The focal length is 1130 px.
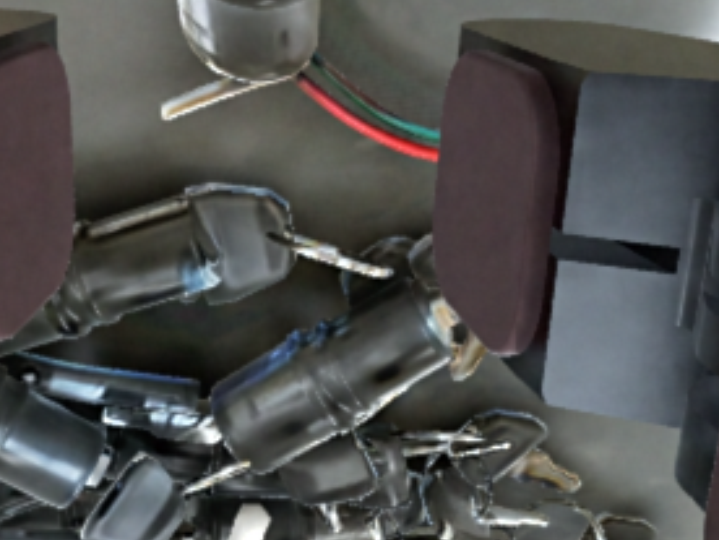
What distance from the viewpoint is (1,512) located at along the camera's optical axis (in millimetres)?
276

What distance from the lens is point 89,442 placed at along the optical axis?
0.242 meters

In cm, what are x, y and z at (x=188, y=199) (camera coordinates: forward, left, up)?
(22.9, 3.5, 1.4)

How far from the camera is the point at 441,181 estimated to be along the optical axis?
0.456ft

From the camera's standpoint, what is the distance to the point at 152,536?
251mm

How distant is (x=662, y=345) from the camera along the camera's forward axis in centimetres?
11.1

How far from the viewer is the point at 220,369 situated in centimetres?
28.6

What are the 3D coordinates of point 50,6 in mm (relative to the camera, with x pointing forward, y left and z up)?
(202, 56, 47)

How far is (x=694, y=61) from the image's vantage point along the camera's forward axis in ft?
0.376

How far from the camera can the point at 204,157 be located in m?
0.231

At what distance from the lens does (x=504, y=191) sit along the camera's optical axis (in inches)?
4.65
